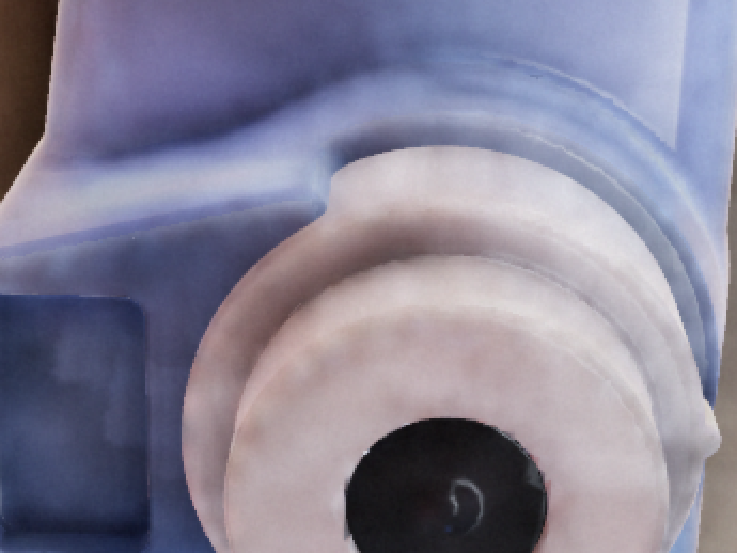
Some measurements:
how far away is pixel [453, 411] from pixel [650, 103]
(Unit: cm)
approximately 3.3 cm

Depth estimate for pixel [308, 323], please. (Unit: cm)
approximately 11.6 cm

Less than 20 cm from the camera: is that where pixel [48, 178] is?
yes

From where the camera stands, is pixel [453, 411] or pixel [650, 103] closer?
pixel [453, 411]

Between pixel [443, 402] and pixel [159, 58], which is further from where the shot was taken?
pixel [159, 58]

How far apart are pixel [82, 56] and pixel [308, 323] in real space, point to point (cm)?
approximately 3.1 cm

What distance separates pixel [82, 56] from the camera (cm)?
approximately 13.4 cm

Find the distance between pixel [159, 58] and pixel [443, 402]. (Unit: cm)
approximately 3.7 cm

